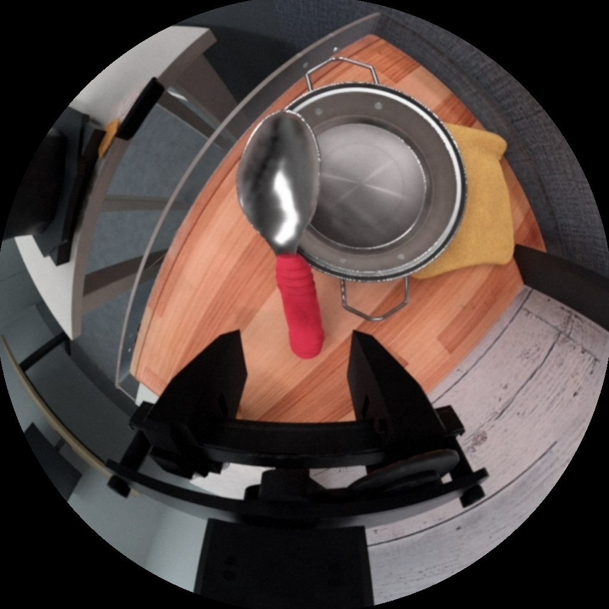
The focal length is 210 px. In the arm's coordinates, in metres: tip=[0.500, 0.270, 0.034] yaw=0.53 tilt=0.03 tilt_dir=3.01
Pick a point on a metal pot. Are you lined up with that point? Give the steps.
Metal pot: at (372, 157)
Where the gripper would land: (299, 326)
Error right in the image ≈ 0.041 m
Error up in the image ≈ 0.095 m
Image right, in the arm's axes = (cos(yaw), sin(yaw)) = (cos(0.53), sin(0.53)) = (0.863, 0.506)
Image up, in the arm's axes = (-sin(yaw), cos(yaw)) = (-0.506, 0.863)
Move = error right · image right + error up · image up = 0.041 · (0.863, 0.506) + 0.095 · (-0.506, 0.863) = (-0.013, 0.103) m
New position = tip + move = (0.500, 0.270) + (-0.013, 0.103) = (0.487, 0.373) m
Distance to move = √((-0.013)² + 0.103²) = 0.104 m
Lined up (within 0.02 m)? 0.104 ≥ 0.02, so no
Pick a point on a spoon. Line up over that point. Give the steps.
Spoon: at (291, 200)
Where the gripper would land: (299, 326)
Error right in the image ≈ -0.003 m
Error up in the image ≈ 0.063 m
Image right, in the arm's axes = (cos(yaw), sin(yaw)) = (cos(0.53), sin(0.53)) = (0.863, 0.506)
Image up, in the arm's axes = (-sin(yaw), cos(yaw)) = (-0.506, 0.863)
Move = error right · image right + error up · image up = -0.003 · (0.863, 0.506) + 0.063 · (-0.506, 0.863) = (-0.034, 0.053) m
New position = tip + move = (0.500, 0.270) + (-0.034, 0.053) = (0.466, 0.323) m
Distance to move = √((-0.034)² + 0.053²) = 0.063 m
Lined up before moving (within 0.02 m)? 0.063 ≥ 0.02, so no
